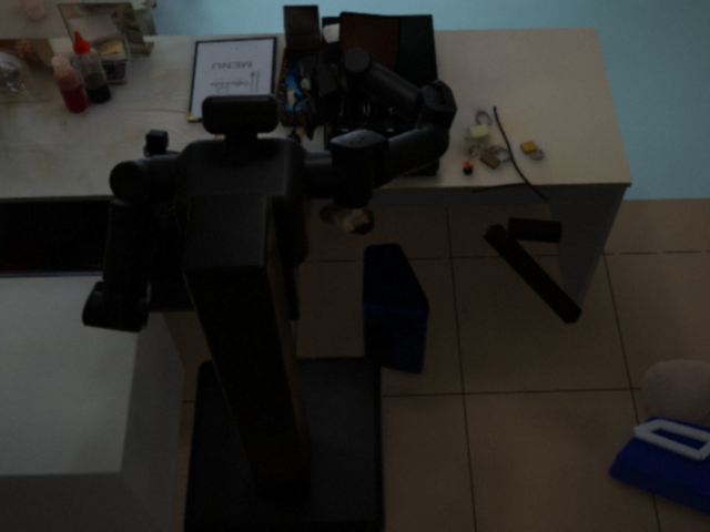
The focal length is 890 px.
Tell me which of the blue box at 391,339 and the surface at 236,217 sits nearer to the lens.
the surface at 236,217
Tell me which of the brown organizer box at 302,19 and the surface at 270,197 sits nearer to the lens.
the surface at 270,197
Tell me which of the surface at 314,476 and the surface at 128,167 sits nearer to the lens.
the surface at 128,167
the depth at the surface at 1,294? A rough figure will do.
approximately 2.5 metres
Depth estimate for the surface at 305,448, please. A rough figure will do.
approximately 2.4 metres
